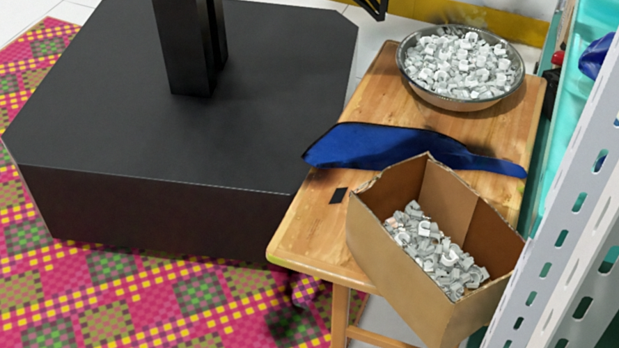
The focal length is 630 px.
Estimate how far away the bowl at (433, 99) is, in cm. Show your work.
Real span ≈ 24.2 cm
Edges: (395, 55), (522, 80)
Apparent span = √((522 − 395)² + (80 − 55)²) = 129 px
Distance from the camera = focal length × real span ÷ apparent span = 630 × 24.2 ÷ 129 = 118.2 cm
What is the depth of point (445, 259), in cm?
89.0
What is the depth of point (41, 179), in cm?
112.5
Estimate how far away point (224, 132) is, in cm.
118.6
